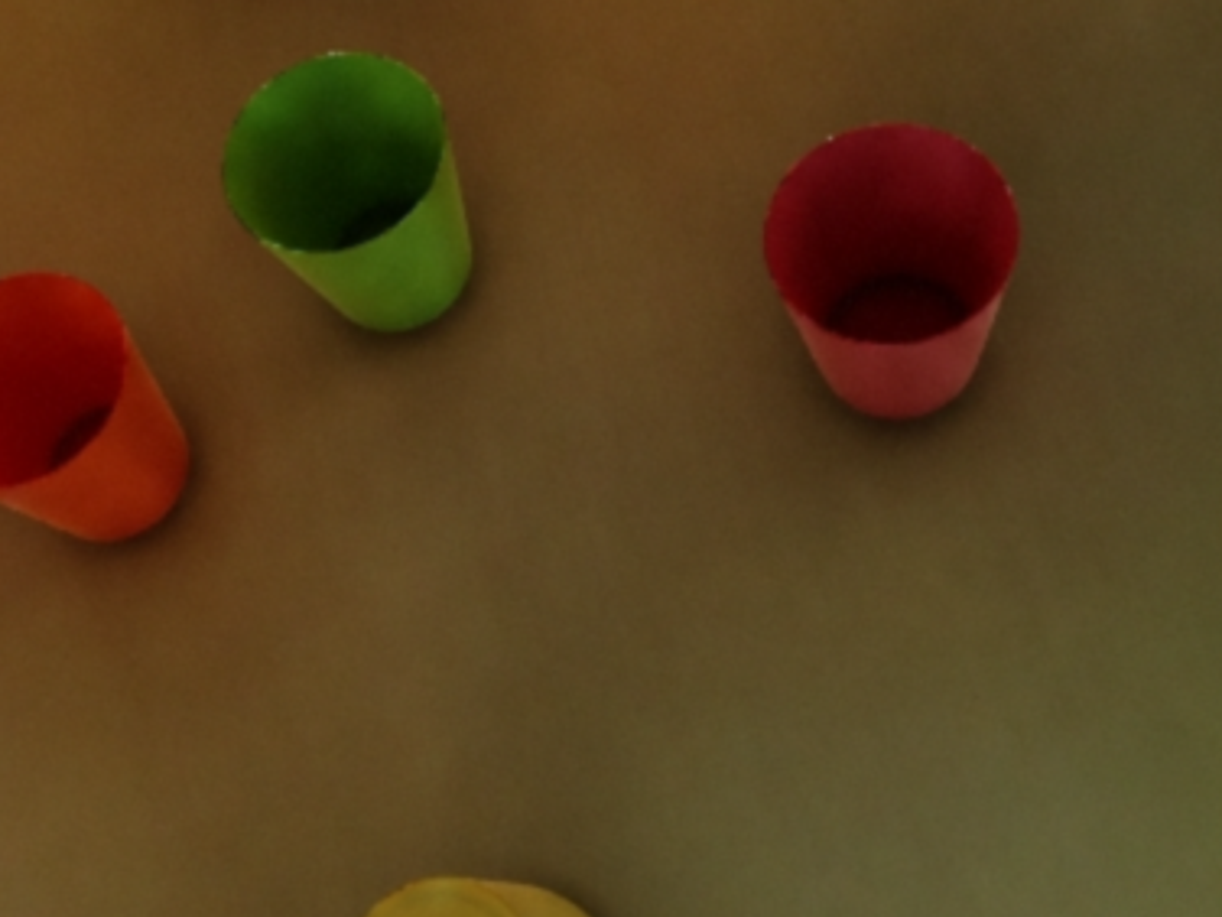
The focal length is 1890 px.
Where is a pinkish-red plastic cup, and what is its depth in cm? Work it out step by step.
Pixel: (924, 212)
Edges: (833, 389), (932, 128)
Apparent span = √((932 − 833)² + (389 − 128)²) = 279 px
Actual span ≈ 9.1 cm
Distance = focal length × actual span / apparent span = 1890 × 9.1 / 279 = 61.6 cm
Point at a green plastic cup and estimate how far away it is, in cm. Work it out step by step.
Pixel: (385, 173)
Edges: (265, 84), (464, 284)
Apparent span = √((464 − 265)² + (284 − 84)²) = 282 px
Actual span ≈ 9.8 cm
Distance = focal length × actual span / apparent span = 1890 × 9.8 / 282 = 65.7 cm
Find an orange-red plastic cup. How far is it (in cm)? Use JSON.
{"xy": [76, 447], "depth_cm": 67.9}
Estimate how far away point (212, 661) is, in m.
0.64
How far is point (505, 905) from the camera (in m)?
0.51
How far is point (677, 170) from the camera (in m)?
0.68
